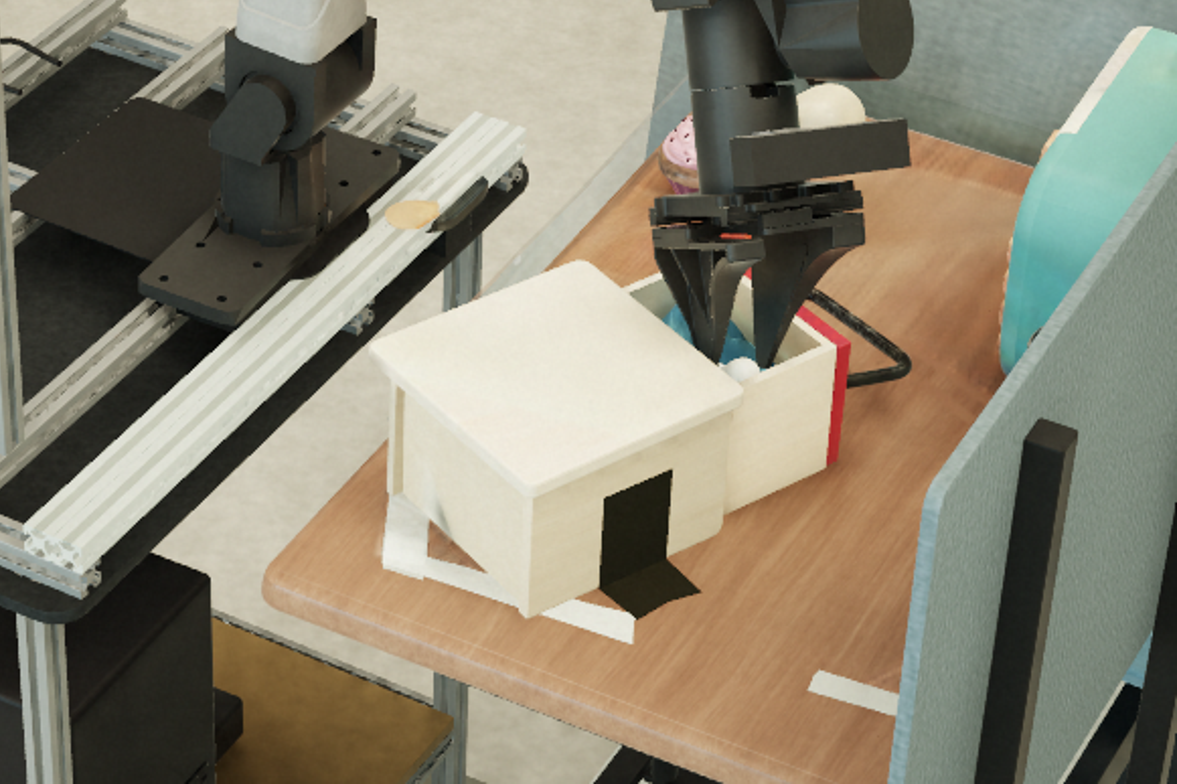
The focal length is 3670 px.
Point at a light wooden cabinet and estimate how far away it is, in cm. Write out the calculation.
Location: (570, 379)
Edge pixels: (431, 318), (685, 548)
Size in the image = √((685 - 431)² + (548 - 318)²) = 343 px
Physical size ≈ 18.7 cm
Depth = focal length × physical size / size in the image = 3670 × 18.7 / 343 = 200.1 cm
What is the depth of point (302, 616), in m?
1.98
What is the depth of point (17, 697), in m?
2.18
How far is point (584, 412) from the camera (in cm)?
194.2
